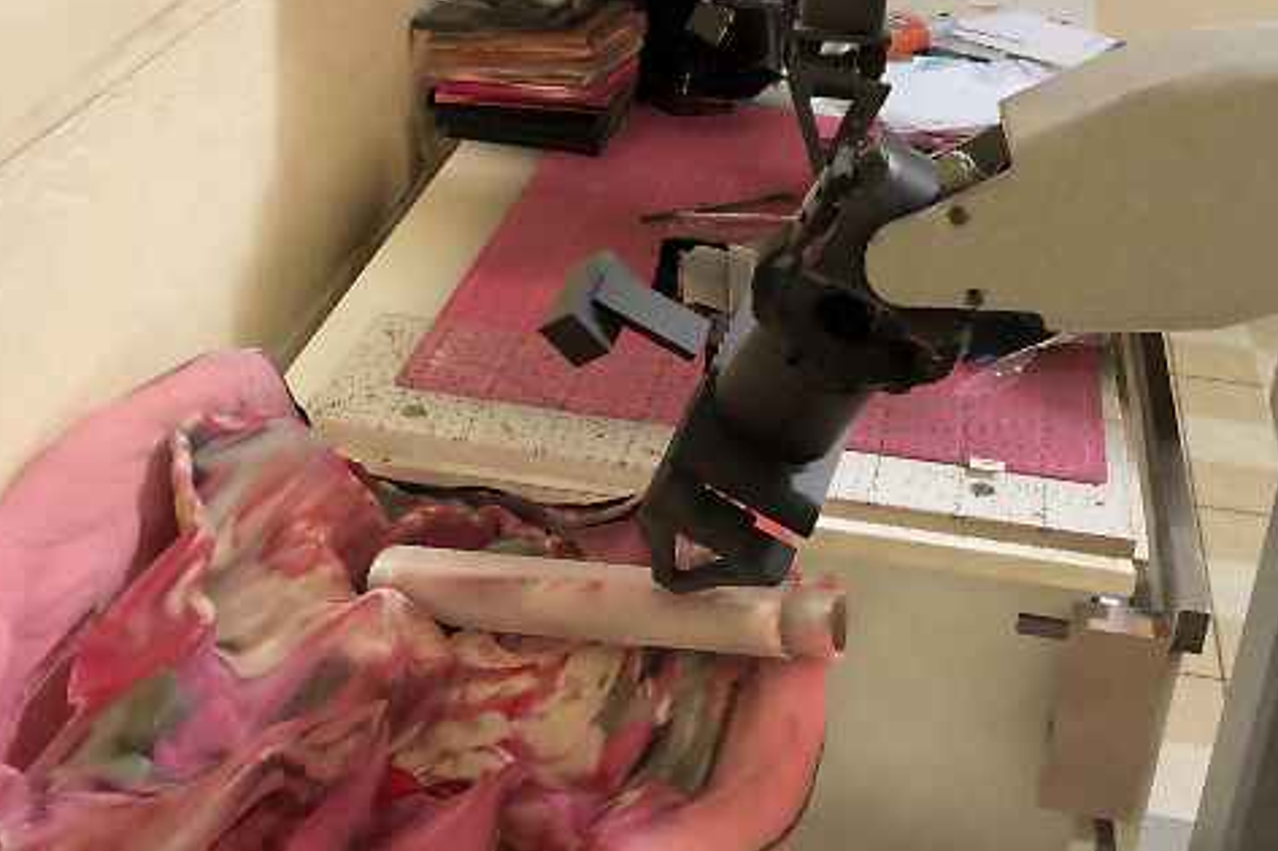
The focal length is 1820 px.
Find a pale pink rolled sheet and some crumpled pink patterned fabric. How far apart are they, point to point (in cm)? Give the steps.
Pale pink rolled sheet: pixel (557, 590), depth: about 89.4 cm
Crumpled pink patterned fabric: pixel (439, 779), depth: about 82.8 cm
Difference across the image: about 9.2 cm
Depth difference = 89.4 - 82.8 = 6.6 cm
Straight-line distance = sqrt(difference across the image^2 + depth difference^2) = sqrt(9.2^2 + 6.6^2) = 11.3 cm
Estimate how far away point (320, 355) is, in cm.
119.4
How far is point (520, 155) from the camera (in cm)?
153.6
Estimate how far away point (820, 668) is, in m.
0.869
